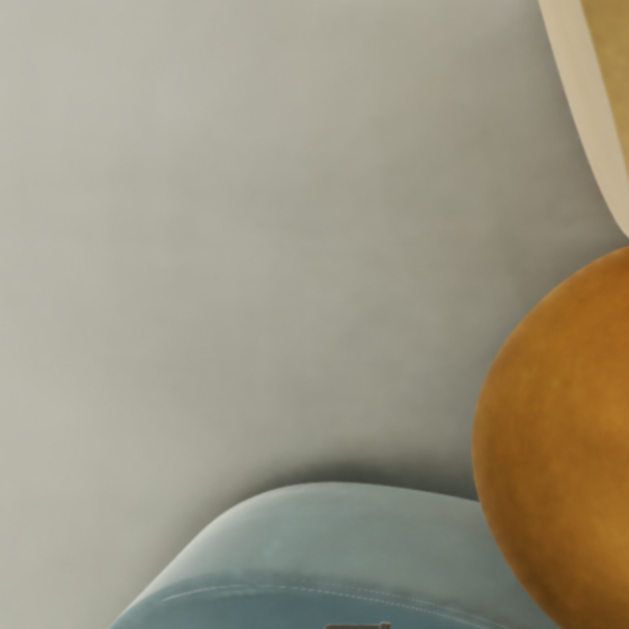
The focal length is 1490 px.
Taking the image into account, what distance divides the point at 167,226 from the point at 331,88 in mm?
48

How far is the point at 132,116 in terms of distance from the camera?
289mm

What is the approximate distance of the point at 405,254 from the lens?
289 mm

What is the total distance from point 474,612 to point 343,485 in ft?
0.151

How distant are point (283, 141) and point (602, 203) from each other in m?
0.061

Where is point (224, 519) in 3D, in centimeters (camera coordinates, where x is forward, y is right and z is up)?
(31.8, -1.9, -4.4)

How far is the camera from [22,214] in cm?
30.9

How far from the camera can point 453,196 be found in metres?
0.279

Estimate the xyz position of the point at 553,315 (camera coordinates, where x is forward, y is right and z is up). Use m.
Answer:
(0.228, 0.037, 0.000)

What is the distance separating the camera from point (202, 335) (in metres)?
0.313

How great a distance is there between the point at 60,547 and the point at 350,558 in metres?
0.099

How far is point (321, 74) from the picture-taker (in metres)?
0.274

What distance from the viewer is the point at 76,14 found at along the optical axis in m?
0.281

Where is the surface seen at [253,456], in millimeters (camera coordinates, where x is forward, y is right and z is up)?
(327, -13, -31)

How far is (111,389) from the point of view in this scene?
328 millimetres

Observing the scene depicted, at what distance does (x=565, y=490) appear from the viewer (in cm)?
21.5
